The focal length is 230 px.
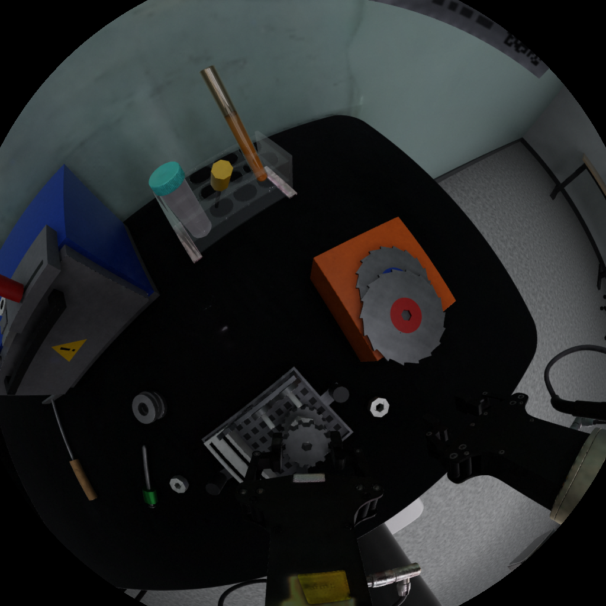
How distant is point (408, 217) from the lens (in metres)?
0.308

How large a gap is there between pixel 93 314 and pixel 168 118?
27.2cm

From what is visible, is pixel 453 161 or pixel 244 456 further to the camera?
pixel 453 161

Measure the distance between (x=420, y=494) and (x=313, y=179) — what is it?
474mm

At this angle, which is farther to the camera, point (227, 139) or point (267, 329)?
point (227, 139)

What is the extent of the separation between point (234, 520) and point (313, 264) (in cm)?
33.2

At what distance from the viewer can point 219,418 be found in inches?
9.25

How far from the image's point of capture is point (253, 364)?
0.252 metres

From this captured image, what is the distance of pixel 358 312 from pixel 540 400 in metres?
1.847

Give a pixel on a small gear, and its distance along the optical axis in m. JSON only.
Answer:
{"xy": [290, 441], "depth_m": 0.166}

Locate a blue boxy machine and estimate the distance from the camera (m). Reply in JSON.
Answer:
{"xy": [70, 294], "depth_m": 0.131}

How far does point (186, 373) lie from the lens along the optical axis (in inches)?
9.69

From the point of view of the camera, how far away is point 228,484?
21.3 cm

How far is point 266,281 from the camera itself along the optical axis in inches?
10.89

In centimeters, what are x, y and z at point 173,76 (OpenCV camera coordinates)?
(-16.2, -28.5, 16.1)

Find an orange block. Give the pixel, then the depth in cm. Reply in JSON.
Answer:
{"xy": [342, 266], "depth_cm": 22.1}

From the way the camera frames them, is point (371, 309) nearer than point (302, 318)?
Yes

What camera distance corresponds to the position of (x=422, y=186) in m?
0.327

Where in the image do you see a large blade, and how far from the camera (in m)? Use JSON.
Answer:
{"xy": [419, 297], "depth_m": 0.209}

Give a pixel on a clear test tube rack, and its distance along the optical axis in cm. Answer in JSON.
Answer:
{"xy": [262, 195], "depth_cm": 26.3}

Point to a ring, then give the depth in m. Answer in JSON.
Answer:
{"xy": [146, 419], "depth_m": 0.206}

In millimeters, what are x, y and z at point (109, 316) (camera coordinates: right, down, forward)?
(-210, 14, 195)

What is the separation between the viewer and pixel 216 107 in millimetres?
246
